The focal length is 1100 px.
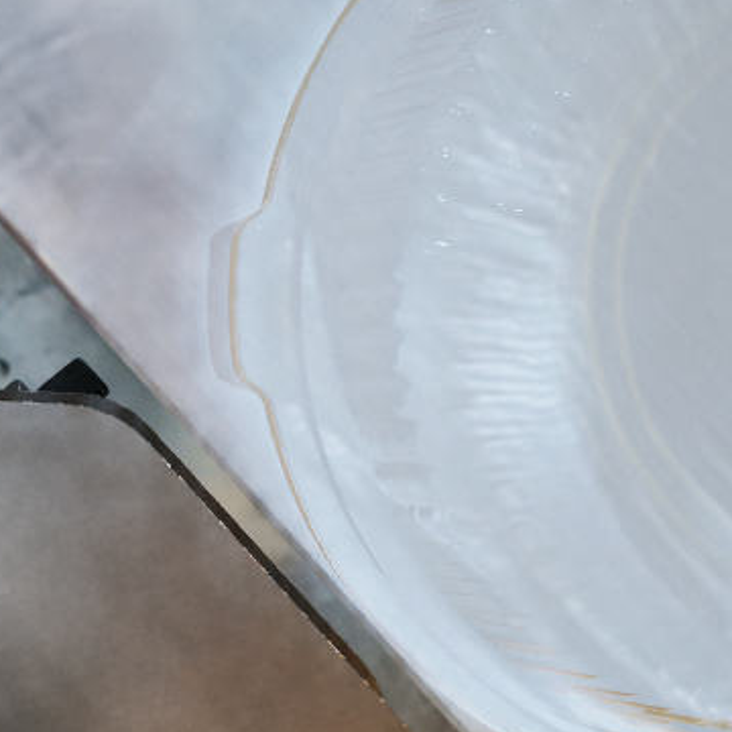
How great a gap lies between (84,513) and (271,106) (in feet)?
1.53

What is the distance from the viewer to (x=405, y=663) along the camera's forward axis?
0.915 ft

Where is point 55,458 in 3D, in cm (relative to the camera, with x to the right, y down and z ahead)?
(-19.5, 5.8, 67.6)

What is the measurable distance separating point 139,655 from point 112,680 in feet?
0.07

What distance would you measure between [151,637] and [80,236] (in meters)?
0.48

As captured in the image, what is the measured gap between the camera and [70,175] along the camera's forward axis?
0.26 m

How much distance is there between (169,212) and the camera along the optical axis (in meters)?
0.27

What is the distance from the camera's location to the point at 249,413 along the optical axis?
269mm

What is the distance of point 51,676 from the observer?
0.68m

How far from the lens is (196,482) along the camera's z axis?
839 millimetres

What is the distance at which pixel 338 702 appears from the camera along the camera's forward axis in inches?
28.12

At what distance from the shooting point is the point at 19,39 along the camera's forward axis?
257mm

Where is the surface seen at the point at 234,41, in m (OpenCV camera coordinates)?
(-0.032, -0.079, 0.267)

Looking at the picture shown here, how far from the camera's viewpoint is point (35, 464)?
2.209ft

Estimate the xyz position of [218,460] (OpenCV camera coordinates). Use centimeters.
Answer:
(-3.7, 2.3, 27.0)
